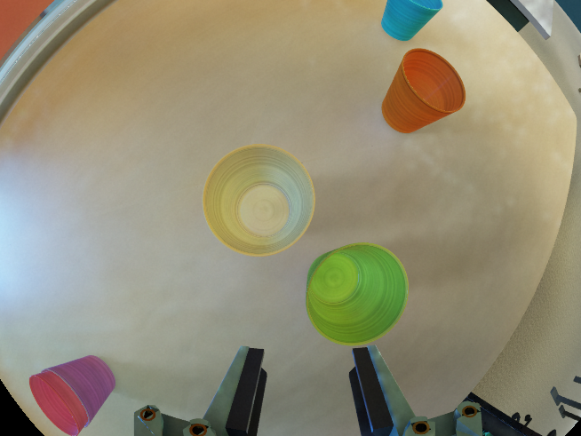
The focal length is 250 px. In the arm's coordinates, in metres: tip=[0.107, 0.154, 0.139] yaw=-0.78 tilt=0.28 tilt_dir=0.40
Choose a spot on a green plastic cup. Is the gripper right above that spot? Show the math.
Green plastic cup: at (368, 308)
Going straight down, the gripper lands at: (292, 301)
Error right in the picture ≈ 0.064 m
Error up in the picture ≈ 0.001 m
Picture right, in the arm's axes = (cos(yaw), sin(yaw)) = (cos(-0.78), sin(-0.78)) = (0.711, -0.703)
Picture up, in the arm's axes = (-sin(yaw), cos(yaw)) = (0.703, 0.711)
Move = error right × picture right + error up × picture up = 0.064 × (0.711, -0.703) + 0.001 × (0.703, 0.711) = (0.046, -0.044) m
Target = tip + move = (0.107, 0.154) + (0.046, -0.044) = (0.153, 0.110) m
Length of the move = √(0.046² + (-0.044)²) = 0.064 m
Lined up (within 0.02 m)? 0.064 ≥ 0.02, so no
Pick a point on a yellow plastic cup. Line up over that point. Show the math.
Yellow plastic cup: at (258, 211)
Going straight down, the gripper lands at: (292, 301)
Error right in the picture ≈ -0.033 m
Error up in the picture ≈ 0.090 m
Picture right, in the arm's axes = (cos(yaw), sin(yaw)) = (cos(-0.78), sin(-0.78)) = (0.711, -0.703)
Picture up, in the arm's axes = (-sin(yaw), cos(yaw)) = (0.703, 0.711)
Move = error right × picture right + error up × picture up = -0.033 × (0.711, -0.703) + 0.090 × (0.703, 0.711) = (0.040, 0.087) m
Target = tip + move = (0.107, 0.154) + (0.040, 0.087) = (0.147, 0.241) m
Length of the move = √(0.040² + 0.087²) = 0.096 m
Lined up to begin with (within 0.02 m)? 0.096 ≥ 0.02, so no
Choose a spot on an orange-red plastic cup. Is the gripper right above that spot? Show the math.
Orange-red plastic cup: at (418, 91)
Going straight down, the gripper lands at: (292, 301)
Error right in the picture ≈ 0.150 m
Error up in the picture ≈ 0.235 m
Picture right, in the arm's axes = (cos(yaw), sin(yaw)) = (cos(-0.78), sin(-0.78)) = (0.711, -0.703)
Picture up, in the arm's axes = (-sin(yaw), cos(yaw)) = (0.703, 0.711)
Move = error right × picture right + error up × picture up = 0.150 × (0.711, -0.703) + 0.235 × (0.703, 0.711) = (0.272, 0.062) m
Target = tip + move = (0.107, 0.154) + (0.272, 0.062) = (0.379, 0.216) m
Length of the move = √(0.272² + 0.062²) = 0.279 m
Lined up (within 0.02 m)? 0.279 ≥ 0.02, so no
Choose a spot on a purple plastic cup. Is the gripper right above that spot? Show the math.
Purple plastic cup: at (96, 372)
Going straight down, the gripper lands at: (292, 301)
Error right in the picture ≈ -0.232 m
Error up in the picture ≈ -0.113 m
Picture right, in the arm's axes = (cos(yaw), sin(yaw)) = (cos(-0.78), sin(-0.78)) = (0.711, -0.703)
Picture up, in the arm's axes = (-sin(yaw), cos(yaw)) = (0.703, 0.711)
Move = error right × picture right + error up × picture up = -0.232 × (0.711, -0.703) + (-0.113) × (0.703, 0.711) = (-0.244, 0.083) m
Target = tip + move = (0.107, 0.154) + (-0.244, 0.083) = (-0.137, 0.237) m
Length of the move = √((-0.244)² + 0.083²) = 0.258 m
Lined up (within 0.02 m)? 0.258 ≥ 0.02, so no
